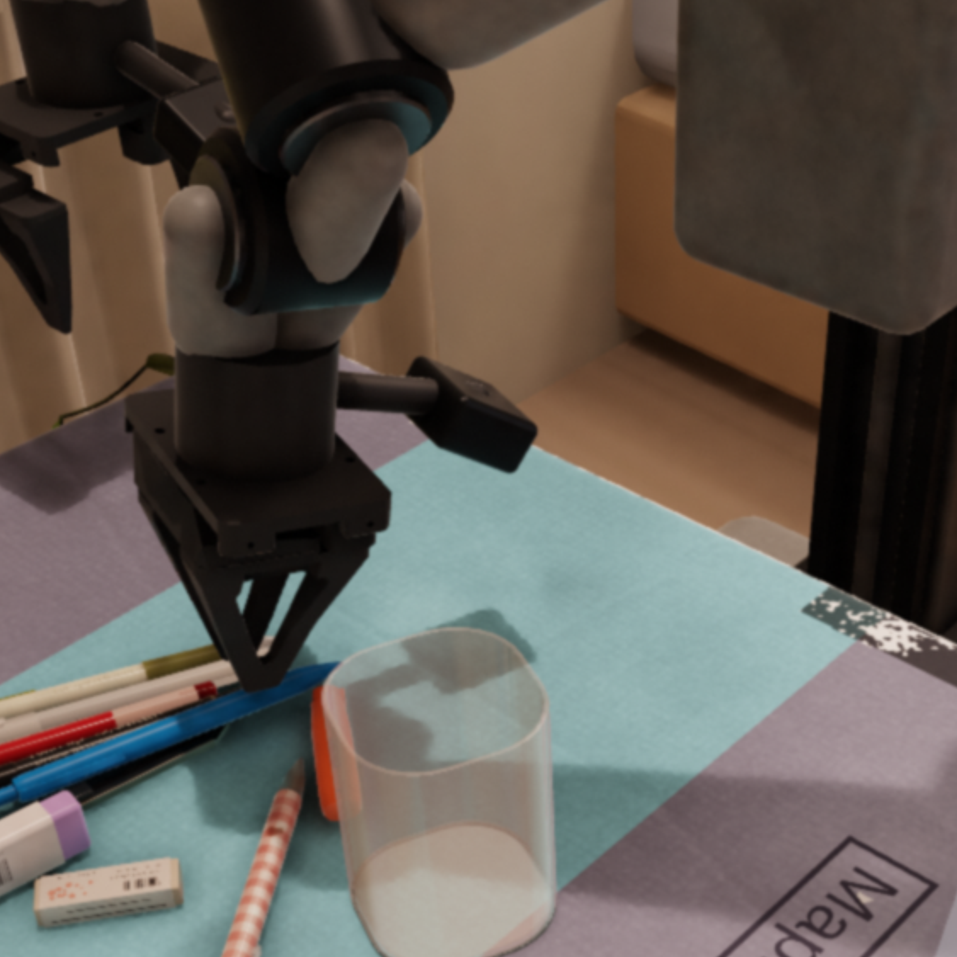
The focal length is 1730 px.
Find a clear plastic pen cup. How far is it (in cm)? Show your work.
Location: (420, 896)
Edge pixels: (338, 816), (552, 785)
Apparent size = sqrt((552 - 338)^2 + (816 - 785)^2) = 216 px
Physical size: about 7.5 cm
Distance from the camera = focal length * physical size / apparent size = 1730 * 7.5 / 216 = 60.1 cm
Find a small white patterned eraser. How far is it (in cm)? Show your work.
Location: (155, 876)
Edge pixels: (34, 903), (181, 881)
Apparent size = sqrt((181 - 34)^2 + (903 - 881)^2) = 149 px
Physical size: about 5.1 cm
Distance from the camera = focal length * physical size / apparent size = 1730 * 5.1 / 149 = 59.2 cm
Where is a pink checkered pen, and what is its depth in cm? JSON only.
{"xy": [240, 945], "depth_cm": 59.9}
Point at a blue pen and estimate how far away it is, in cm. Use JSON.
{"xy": [102, 762], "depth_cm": 66.7}
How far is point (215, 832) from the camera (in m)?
0.657
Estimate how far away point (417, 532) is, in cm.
80.8
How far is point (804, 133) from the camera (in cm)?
86.6
